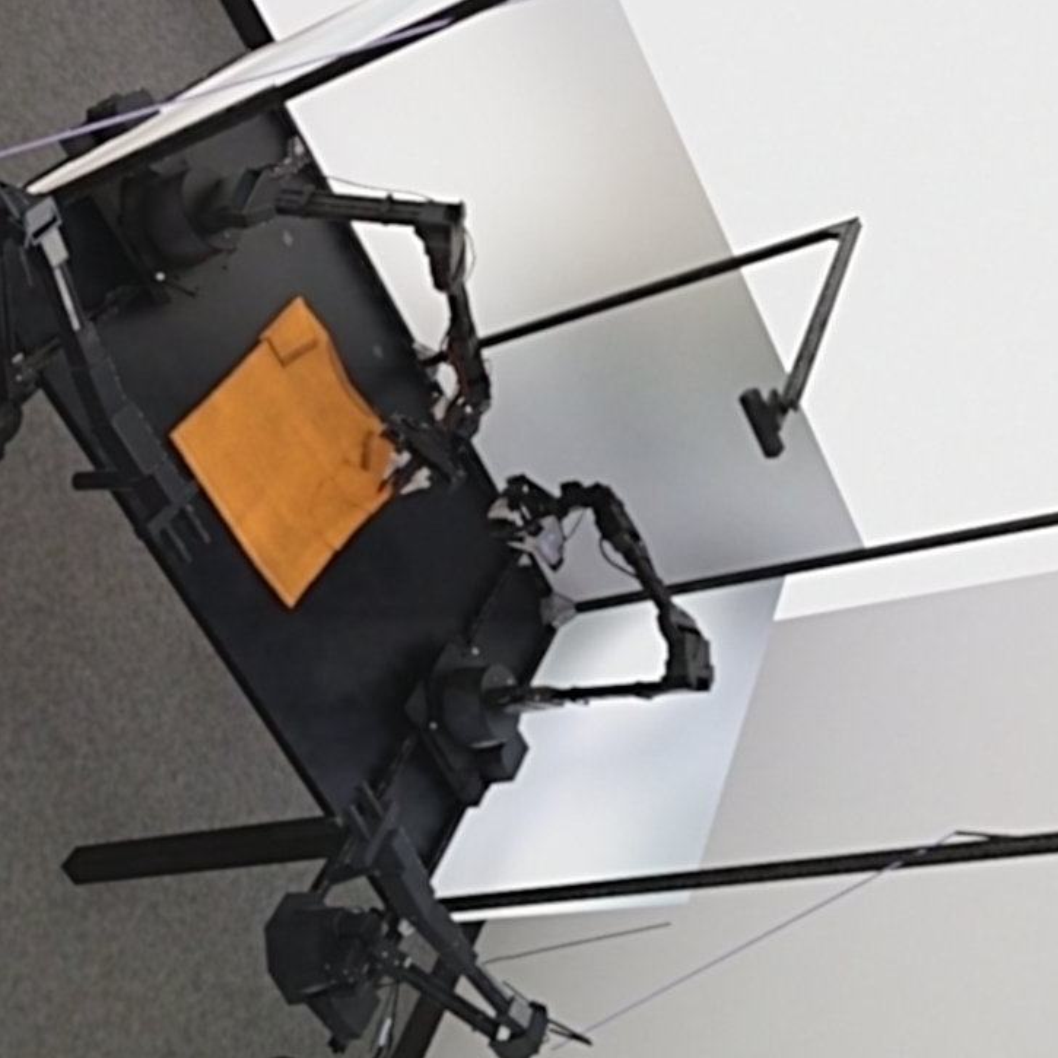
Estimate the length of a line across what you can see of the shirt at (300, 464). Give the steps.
Physical size ≈ 31.7 cm
Edge pixels: (236, 368), (349, 536)
Size in the image = √((349 − 236)² + (536 − 368)²) = 202 px
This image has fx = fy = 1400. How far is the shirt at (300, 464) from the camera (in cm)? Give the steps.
Distance = focal length × physical size ÷ size in the image = 1400 × 31.7 ÷ 202 = 219.7 cm
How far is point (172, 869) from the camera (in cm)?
240.3
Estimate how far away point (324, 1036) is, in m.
2.968
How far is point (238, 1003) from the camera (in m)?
2.793
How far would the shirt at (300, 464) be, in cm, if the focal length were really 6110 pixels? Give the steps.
Distance = focal length × physical size ÷ size in the image = 6110 × 31.7 ÷ 202 = 958.8 cm
